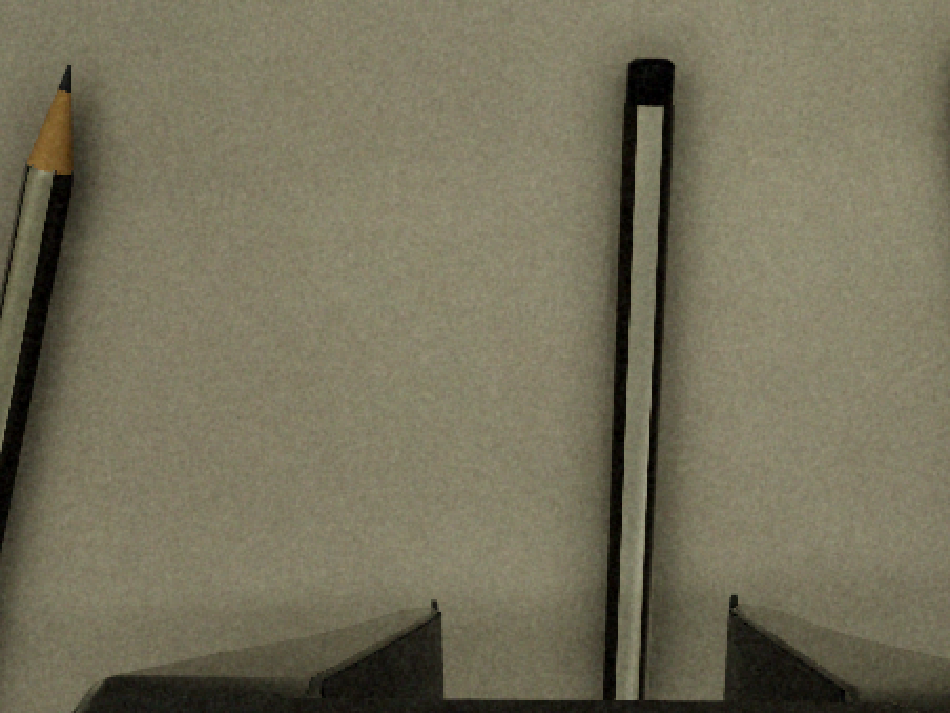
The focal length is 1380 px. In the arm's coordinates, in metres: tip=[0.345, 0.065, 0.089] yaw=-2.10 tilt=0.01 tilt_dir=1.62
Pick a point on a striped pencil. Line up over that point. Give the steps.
Striped pencil: pixel (1, 472)
Spot straight below the gripper: (584, 504)
Error right in the image ≈ -0.097 m
Error up in the image ≈ 0.007 m
Image right, in the arm's axes = (cos(yaw), sin(yaw)) = (cos(-2.10), sin(-2.10)) = (-0.505, -0.863)
Image up, in the arm's axes = (-sin(yaw), cos(yaw)) = (0.863, -0.505)
Move = error right × image right + error up × image up = -0.097 × (-0.505, -0.863) + 0.007 × (0.863, -0.505) = (0.055, 0.080) m
Target = tip + move = (0.345, 0.065) + (0.055, 0.080) = (0.400, 0.145) m
Length of the move = √(0.055² + 0.080²) = 0.097 m
Lined up to begin with (within 0.02 m)? 0.097 ≥ 0.02, so no
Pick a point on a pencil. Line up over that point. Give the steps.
Pencil: pixel (635, 202)
Spot straight below the gripper: (584, 504)
Error right in the image ≈ 0.007 m
Error up in the image ≈ 0.053 m
Image right, in the arm's axes = (cos(yaw), sin(yaw)) = (cos(-2.10), sin(-2.10)) = (-0.505, -0.863)
Image up, in the arm's axes = (-sin(yaw), cos(yaw)) = (0.863, -0.505)
Move = error right × image right + error up × image up = 0.007 × (-0.505, -0.863) + 0.053 × (0.863, -0.505) = (0.042, -0.033) m
Target = tip + move = (0.345, 0.065) + (0.042, -0.033) = (0.387, 0.032) m
Length of the move = √(0.042² + (-0.033)²) = 0.053 m
Lined up to begin with (within 0.02 m)? 0.053 ≥ 0.02, so no
